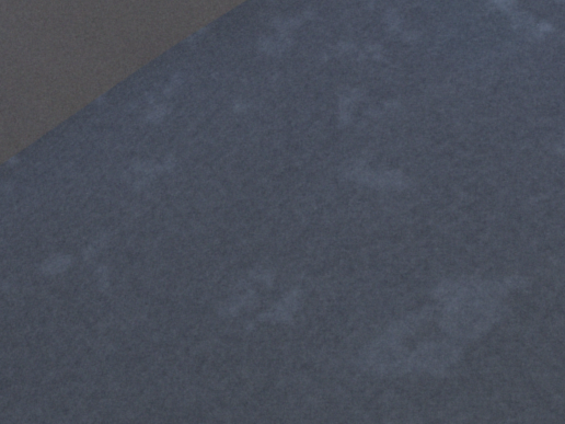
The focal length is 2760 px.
camera depth of the point at (48,236) ... 0.634 meters
sensor-to-point at (106,102) distance ... 0.701 meters
sensor-to-point at (193,350) distance ... 0.549 meters
